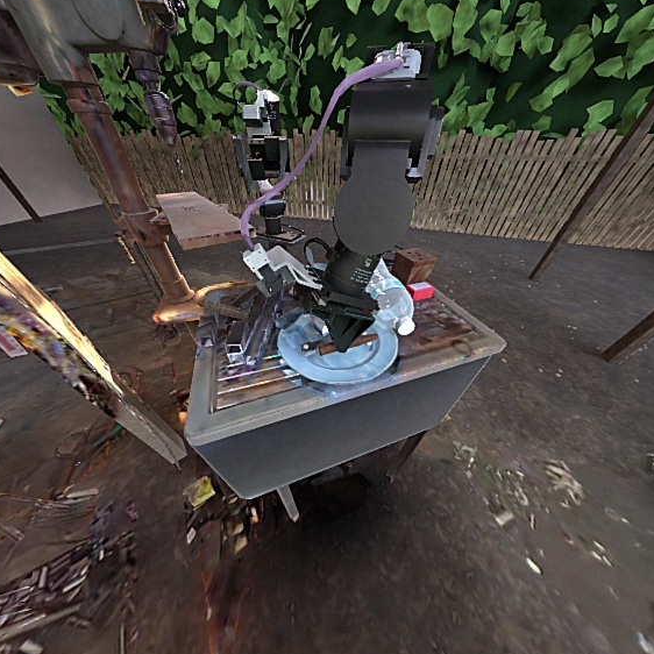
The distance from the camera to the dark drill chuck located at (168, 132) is 531 mm.
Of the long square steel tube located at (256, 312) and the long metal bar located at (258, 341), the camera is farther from the long square steel tube.
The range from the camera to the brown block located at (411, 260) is 503 mm.
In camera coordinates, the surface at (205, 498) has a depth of 1003 mm.
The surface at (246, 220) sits 220 mm from the camera.
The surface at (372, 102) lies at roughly 195 mm from the camera.
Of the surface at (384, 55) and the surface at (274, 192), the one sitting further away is the surface at (384, 55).
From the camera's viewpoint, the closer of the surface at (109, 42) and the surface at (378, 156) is the surface at (378, 156).
